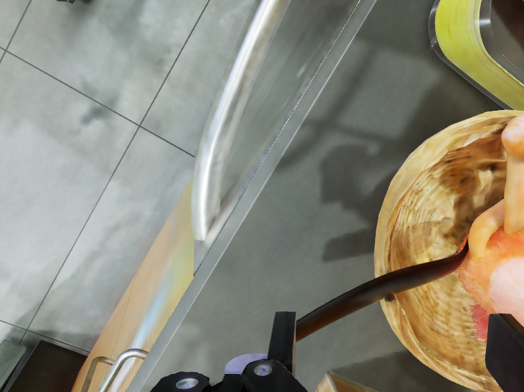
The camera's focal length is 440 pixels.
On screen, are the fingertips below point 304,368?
no
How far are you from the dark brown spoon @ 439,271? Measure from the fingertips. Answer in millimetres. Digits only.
109
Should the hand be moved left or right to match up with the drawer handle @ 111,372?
left
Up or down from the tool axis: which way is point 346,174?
up
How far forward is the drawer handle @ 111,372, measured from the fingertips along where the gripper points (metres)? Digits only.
0.210
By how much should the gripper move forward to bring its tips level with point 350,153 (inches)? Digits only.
5.6
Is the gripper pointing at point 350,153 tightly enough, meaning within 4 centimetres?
no
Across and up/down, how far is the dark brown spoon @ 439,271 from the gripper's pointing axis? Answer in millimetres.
right: 49, then down: 10
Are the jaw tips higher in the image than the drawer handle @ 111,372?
yes
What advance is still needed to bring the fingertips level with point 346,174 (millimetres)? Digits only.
143
